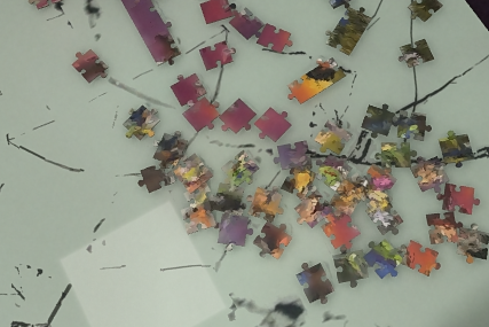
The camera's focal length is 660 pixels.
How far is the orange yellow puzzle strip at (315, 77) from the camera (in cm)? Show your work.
True size ≈ 7.1 cm
Edges: (287, 97), (337, 63)
Size in the image = √((337 - 287)² + (97 - 63)²) = 60 px
Distance = focal length · true size / size in the image = 660 · 7.1 / 60 = 78.1 cm
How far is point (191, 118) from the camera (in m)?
0.75
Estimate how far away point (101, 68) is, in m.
0.77
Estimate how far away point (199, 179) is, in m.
0.73
